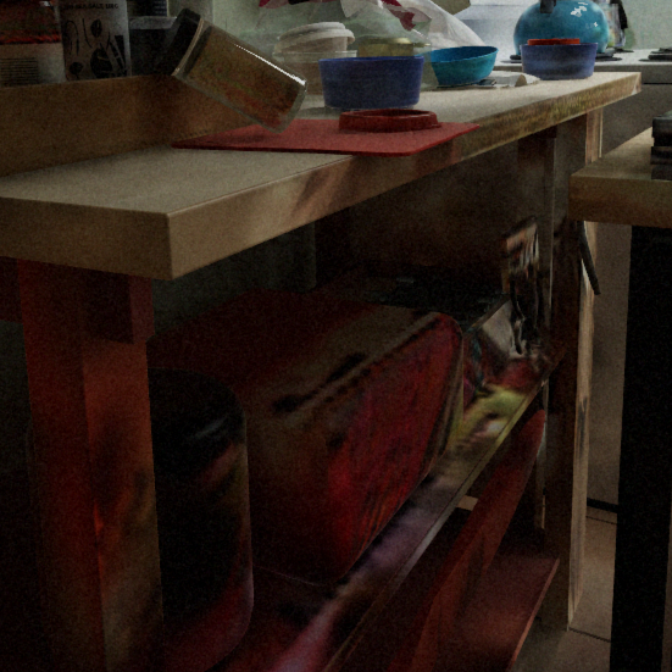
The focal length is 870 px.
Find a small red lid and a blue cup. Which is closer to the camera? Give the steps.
Small red lid: pixel (381, 120), depth ≈ 64.8 cm
Blue cup: pixel (546, 66), depth ≈ 123.8 cm
Compare the depths: 64.8 < 123.8
Closer to the camera: small red lid
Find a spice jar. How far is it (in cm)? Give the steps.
Position in the image: (259, 92)
Endpoints: (188, 47), (298, 109)
Apparent size = √((298 - 188)² + (109 - 47)²) = 126 px
Physical size ≈ 9.0 cm
Distance = focal length × physical size / apparent size = 870 × 9.0 / 126 = 62.1 cm
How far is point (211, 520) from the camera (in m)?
0.64
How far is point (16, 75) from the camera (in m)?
0.55
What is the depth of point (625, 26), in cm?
214.5
